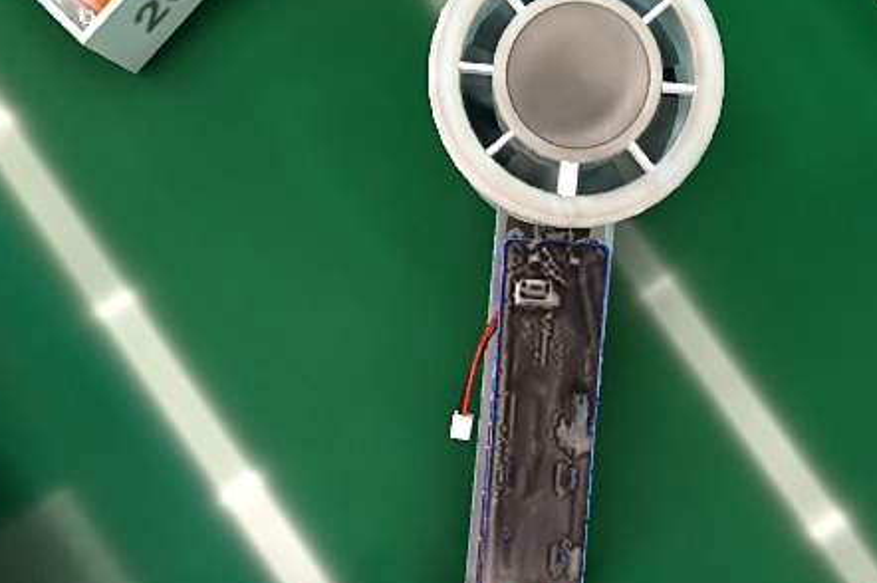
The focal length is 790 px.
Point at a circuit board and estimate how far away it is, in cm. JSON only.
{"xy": [544, 431], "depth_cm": 17.2}
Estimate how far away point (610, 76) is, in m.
0.154
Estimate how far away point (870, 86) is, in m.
0.223
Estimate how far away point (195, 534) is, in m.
0.204
